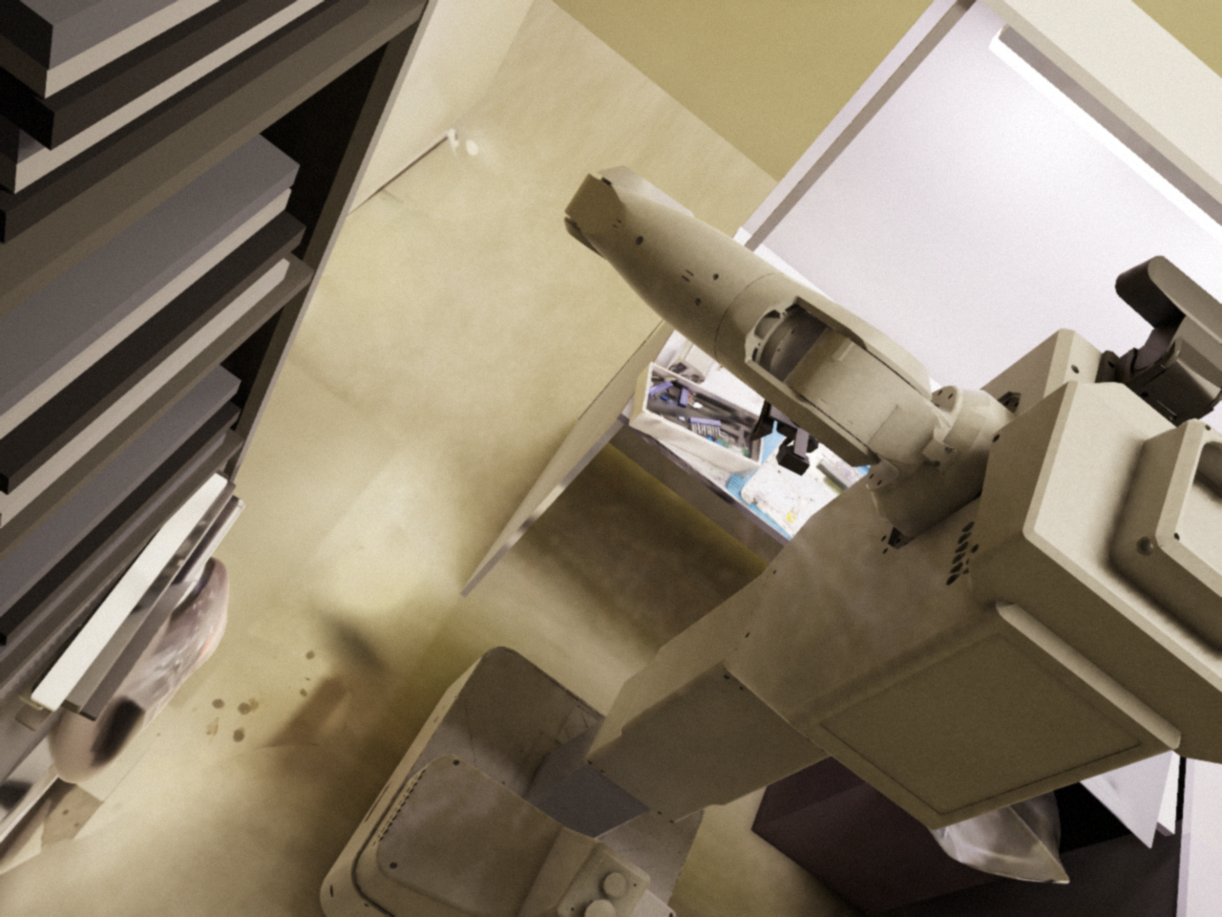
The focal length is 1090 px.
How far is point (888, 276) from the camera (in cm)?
203.6
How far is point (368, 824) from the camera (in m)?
1.763
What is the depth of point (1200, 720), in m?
0.808
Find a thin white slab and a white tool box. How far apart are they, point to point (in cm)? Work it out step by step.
Thin white slab: pixel (114, 607), depth ≈ 125.8 cm
White tool box: pixel (736, 424), depth ≈ 178.6 cm
Difference across the image ≈ 81.5 cm
Depth difference = 178.6 - 125.8 = 52.8 cm
Total distance = sqrt(difference across the image^2 + depth difference^2) = sqrt(81.5^2 + 52.8^2) = 97.1 cm
